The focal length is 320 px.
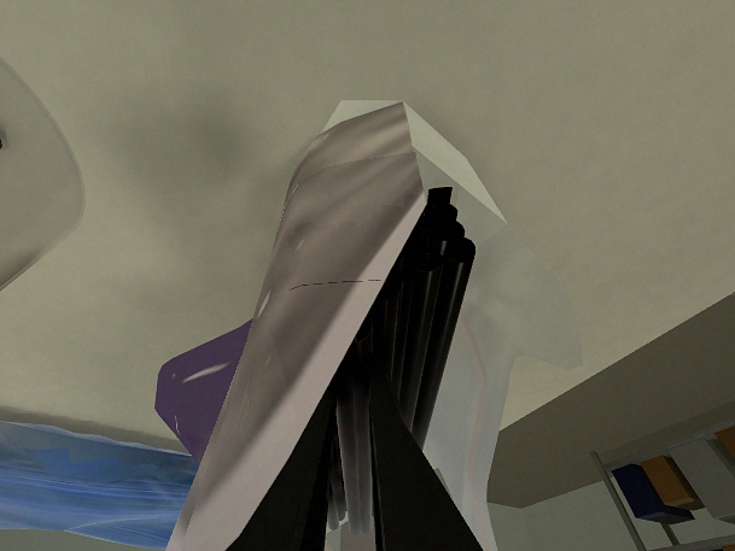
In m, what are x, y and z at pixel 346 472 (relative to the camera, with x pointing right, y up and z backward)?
(-0.010, -0.099, -0.162)

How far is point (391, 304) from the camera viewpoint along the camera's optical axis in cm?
9.9

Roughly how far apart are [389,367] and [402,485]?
0.181 feet

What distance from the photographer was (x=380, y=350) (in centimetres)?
11.3

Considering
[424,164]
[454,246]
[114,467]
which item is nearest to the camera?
[454,246]

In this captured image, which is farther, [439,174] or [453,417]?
[453,417]

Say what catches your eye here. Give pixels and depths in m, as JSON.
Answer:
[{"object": "black straw", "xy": [445, 308], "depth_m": 0.107}]

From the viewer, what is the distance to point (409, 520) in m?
0.060

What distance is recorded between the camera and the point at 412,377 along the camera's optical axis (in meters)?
0.134

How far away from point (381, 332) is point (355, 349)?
0.041ft

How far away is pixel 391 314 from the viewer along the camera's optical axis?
0.102m

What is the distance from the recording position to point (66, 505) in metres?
0.271

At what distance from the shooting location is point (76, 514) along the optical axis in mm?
279

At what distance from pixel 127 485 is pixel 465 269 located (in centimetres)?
33.2

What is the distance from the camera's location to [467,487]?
0.207 metres

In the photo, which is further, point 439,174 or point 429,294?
point 439,174

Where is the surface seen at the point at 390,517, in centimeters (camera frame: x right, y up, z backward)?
(0.4, -4.6, -6.0)

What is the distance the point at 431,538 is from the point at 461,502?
0.660 feet
